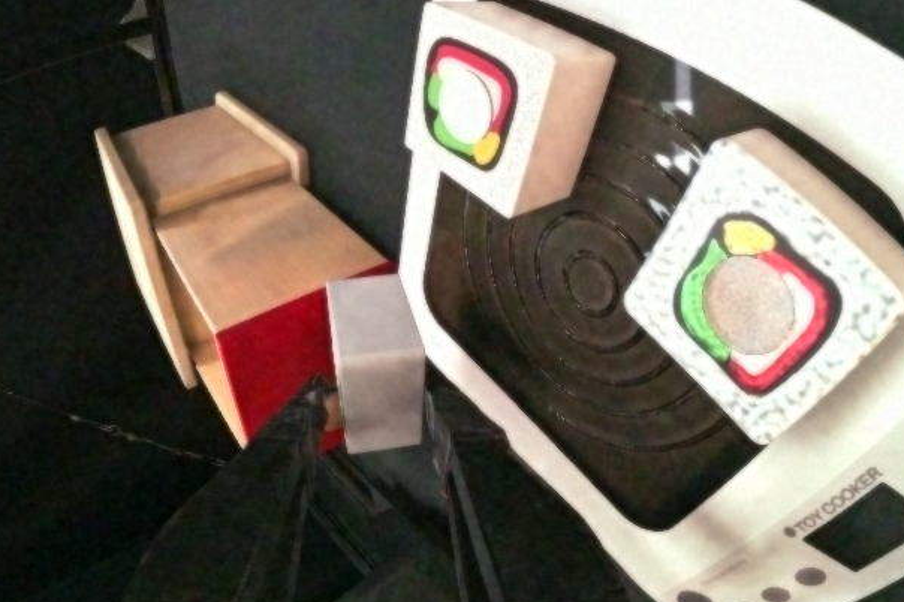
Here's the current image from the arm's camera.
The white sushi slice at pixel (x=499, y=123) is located 0.075m from the end effector's fingertips.
